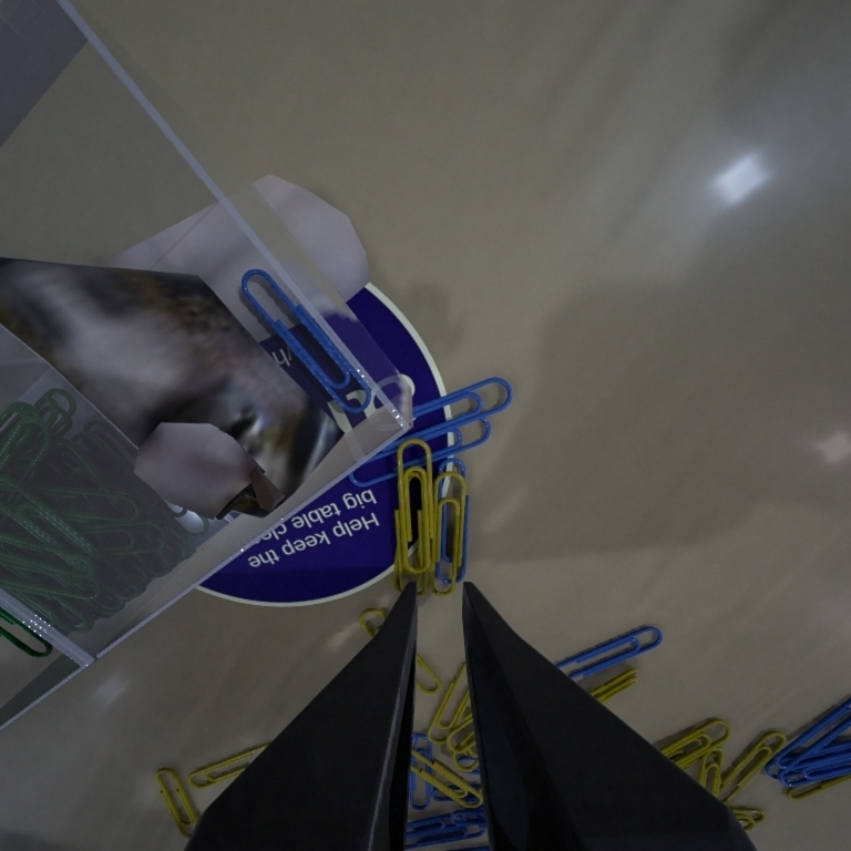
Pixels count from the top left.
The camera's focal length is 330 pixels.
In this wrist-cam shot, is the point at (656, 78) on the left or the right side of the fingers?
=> Right.
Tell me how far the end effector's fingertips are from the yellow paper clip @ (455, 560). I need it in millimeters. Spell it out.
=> Fourteen millimetres.
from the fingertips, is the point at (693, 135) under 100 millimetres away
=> Nope.
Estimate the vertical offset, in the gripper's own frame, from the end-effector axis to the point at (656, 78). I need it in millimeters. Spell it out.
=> One hundred forty-seven millimetres up.
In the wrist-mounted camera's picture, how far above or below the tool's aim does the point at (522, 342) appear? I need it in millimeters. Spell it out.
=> Eighty-one millimetres up.
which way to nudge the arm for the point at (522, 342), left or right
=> Right.
